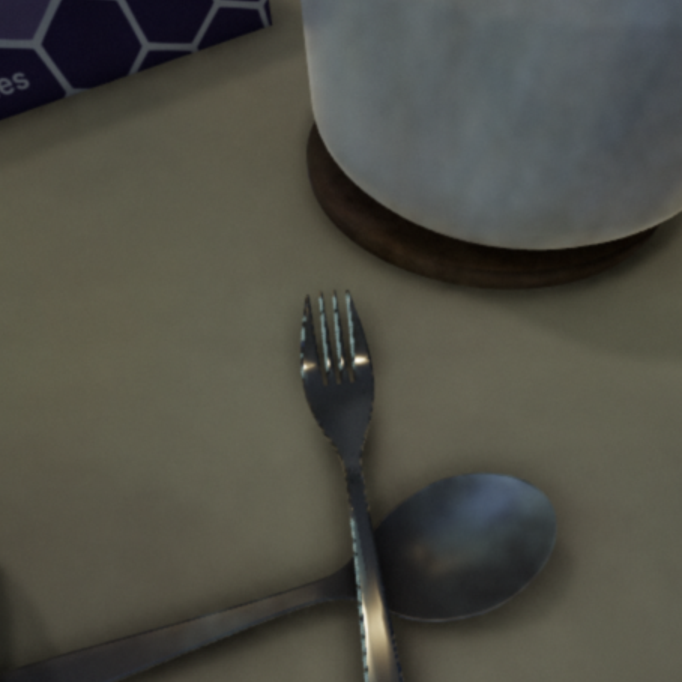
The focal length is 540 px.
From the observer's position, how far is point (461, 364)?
0.703ft

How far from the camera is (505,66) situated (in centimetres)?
15.9

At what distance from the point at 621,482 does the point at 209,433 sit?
14.7 centimetres

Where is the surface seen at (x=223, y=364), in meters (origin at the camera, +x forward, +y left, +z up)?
(0.217, 0.047, -0.010)

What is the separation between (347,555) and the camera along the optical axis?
171 millimetres

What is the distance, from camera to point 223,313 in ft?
0.764

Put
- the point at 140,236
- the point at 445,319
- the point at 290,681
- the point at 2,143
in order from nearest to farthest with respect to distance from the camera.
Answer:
the point at 290,681, the point at 445,319, the point at 140,236, the point at 2,143

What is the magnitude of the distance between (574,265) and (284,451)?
145 mm

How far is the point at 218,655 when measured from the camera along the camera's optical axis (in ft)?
0.510

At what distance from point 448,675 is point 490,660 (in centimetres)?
1.3

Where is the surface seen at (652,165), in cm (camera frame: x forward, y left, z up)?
(18.2, -10.5, 5.9)

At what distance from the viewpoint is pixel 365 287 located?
24.0 centimetres

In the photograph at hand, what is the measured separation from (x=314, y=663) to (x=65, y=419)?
12.6cm

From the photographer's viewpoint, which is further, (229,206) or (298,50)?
(298,50)

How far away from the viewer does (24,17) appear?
299mm

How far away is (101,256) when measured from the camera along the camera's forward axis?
0.837 ft

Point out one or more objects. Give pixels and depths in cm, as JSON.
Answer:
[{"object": "silver spoon", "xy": [445, 546], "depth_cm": 16.9}]

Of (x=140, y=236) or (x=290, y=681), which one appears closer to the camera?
(x=290, y=681)
